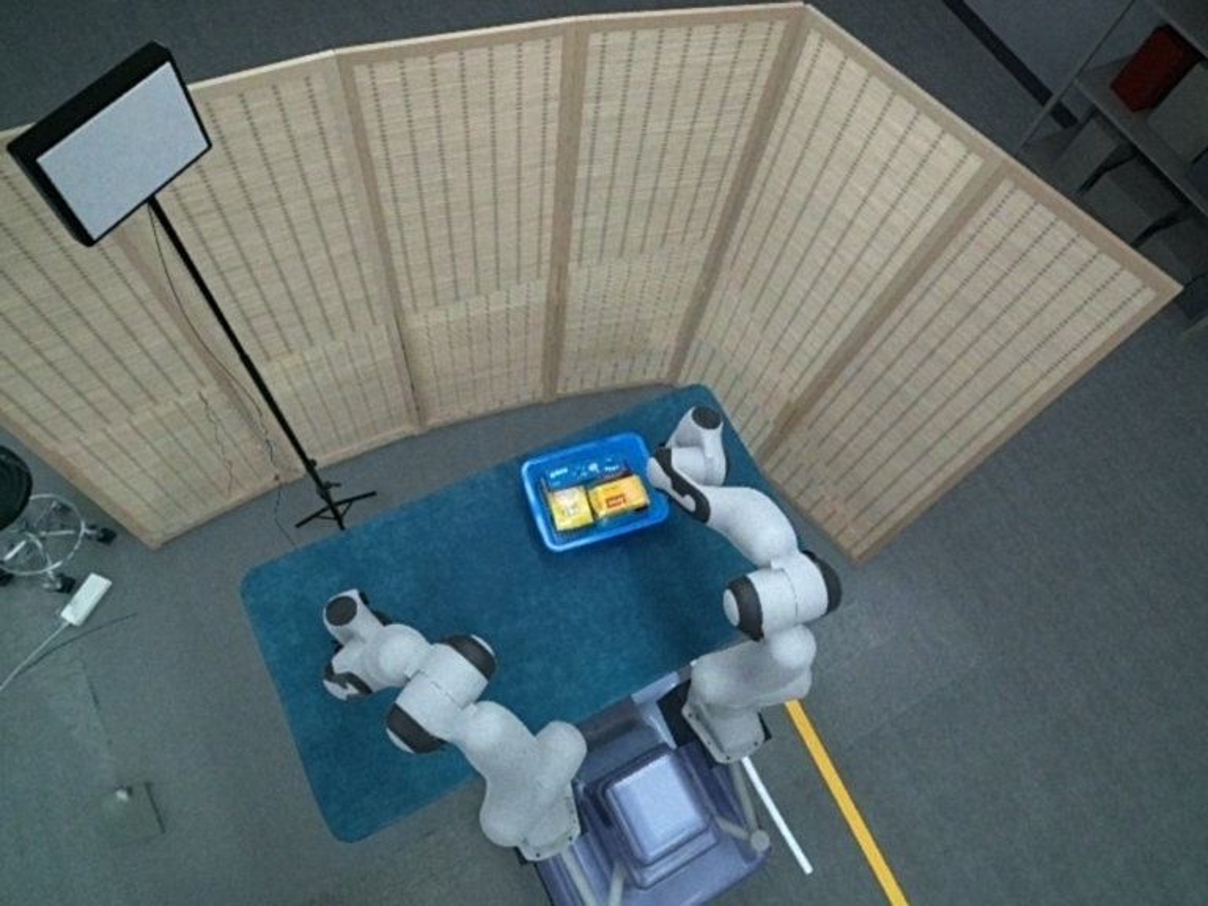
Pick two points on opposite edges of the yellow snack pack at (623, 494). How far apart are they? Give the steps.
True size ≈ 15.0 cm
Edge pixels: (593, 505), (644, 488)
Size in the image = sqrt((644 - 593)^2 + (505 - 488)^2) = 54 px
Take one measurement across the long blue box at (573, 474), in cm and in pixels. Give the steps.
True size ≈ 22.0 cm
Edge pixels: (544, 482), (622, 463)
Size in the image = sqrt((622 - 544)^2 + (482 - 463)^2) = 80 px
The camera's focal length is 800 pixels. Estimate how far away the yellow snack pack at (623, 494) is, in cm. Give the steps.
Distance = focal length * true size / size in the image = 800 * 15.0 / 54 = 222.2 cm
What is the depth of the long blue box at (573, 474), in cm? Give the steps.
Distance = focal length * true size / size in the image = 800 * 22.0 / 80 = 220.0 cm
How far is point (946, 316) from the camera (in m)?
2.002
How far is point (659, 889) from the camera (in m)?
2.143
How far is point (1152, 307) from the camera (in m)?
1.596
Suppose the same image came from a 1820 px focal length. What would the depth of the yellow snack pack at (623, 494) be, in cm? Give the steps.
Distance = focal length * true size / size in the image = 1820 * 15.0 / 54 = 505.6 cm
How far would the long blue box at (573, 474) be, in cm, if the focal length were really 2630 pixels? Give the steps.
Distance = focal length * true size / size in the image = 2630 * 22.0 / 80 = 723.2 cm
